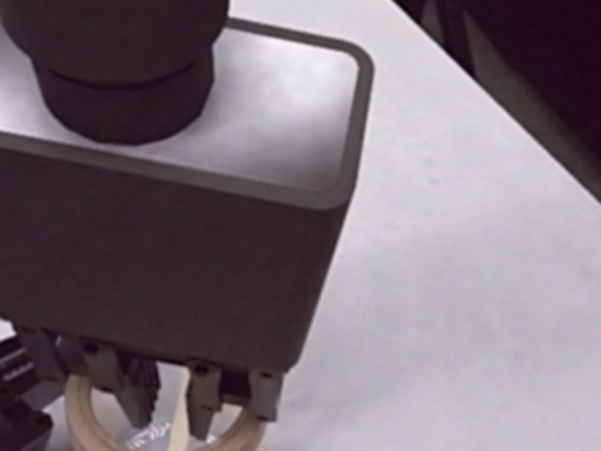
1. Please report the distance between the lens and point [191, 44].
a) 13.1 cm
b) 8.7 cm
a)
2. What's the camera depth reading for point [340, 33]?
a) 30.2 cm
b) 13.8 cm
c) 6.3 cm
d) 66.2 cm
d)
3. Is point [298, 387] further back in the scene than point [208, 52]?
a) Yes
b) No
a)
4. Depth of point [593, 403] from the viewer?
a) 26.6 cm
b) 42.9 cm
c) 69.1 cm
b)
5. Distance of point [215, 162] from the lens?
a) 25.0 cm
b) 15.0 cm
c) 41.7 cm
b)
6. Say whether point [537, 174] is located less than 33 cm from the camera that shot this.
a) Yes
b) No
b)
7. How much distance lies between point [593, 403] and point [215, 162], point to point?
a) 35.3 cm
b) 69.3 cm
a)
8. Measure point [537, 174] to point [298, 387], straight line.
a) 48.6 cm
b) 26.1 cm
b)
